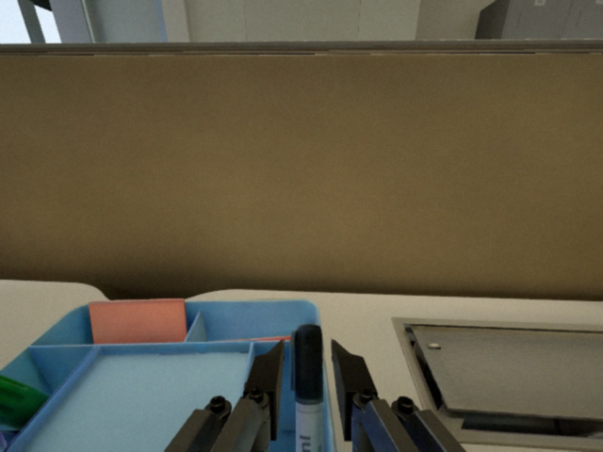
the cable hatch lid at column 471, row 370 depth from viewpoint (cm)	26.3
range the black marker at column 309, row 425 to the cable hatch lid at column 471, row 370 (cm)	20.6
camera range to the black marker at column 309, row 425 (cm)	14.8
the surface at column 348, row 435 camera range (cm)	10.0
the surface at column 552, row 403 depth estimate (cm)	23.2
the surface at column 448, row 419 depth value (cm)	23.0
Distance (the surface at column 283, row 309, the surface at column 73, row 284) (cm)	38.9
